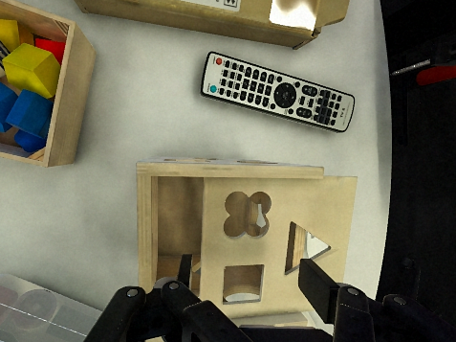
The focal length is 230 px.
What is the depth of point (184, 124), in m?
0.285
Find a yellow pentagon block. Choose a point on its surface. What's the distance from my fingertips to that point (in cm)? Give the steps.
Where the fingertips would meet: pixel (243, 262), depth ≈ 16.5 cm
Yellow pentagon block: pixel (36, 78), depth ≈ 19.3 cm
Ahead = object depth - fingertip depth = 19.3 - 16.5 = 2.8 cm
Right of the fingertips ≈ -17.2 cm
Down from the fingertips ≈ -14.8 cm
Total distance = √(ahead² + right² + down²) = √(2.8² + (-17.2)² + (-14.8)²) = 22.9 cm
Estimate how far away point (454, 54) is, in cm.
25.3
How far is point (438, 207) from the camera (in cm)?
134.8
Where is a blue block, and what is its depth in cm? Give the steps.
Pixel: (37, 110)
Edges: (24, 131), (41, 95)
Apparent size = √((41 - 24)² + (131 - 95)²) = 40 px
Physical size ≈ 3.6 cm
Depth = focal length × physical size / apparent size = 230 × 3.6 / 40 = 20.7 cm
